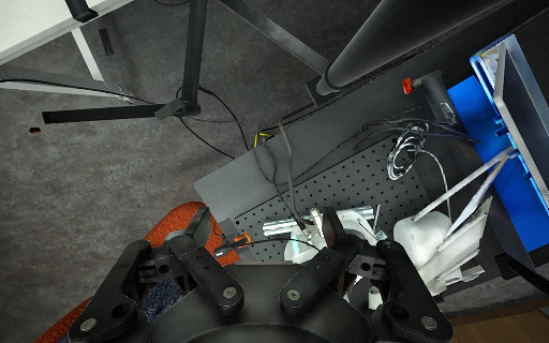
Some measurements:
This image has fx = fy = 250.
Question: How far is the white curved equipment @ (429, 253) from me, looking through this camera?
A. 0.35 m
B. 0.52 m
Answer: B

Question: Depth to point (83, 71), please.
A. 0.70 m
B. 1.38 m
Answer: B

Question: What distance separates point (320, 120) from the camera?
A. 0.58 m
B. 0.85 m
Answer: A

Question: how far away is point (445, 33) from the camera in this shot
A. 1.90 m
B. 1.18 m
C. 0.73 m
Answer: B

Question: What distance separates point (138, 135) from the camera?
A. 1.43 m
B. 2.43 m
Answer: A

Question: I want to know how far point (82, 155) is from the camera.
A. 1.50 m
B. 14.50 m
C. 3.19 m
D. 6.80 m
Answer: A

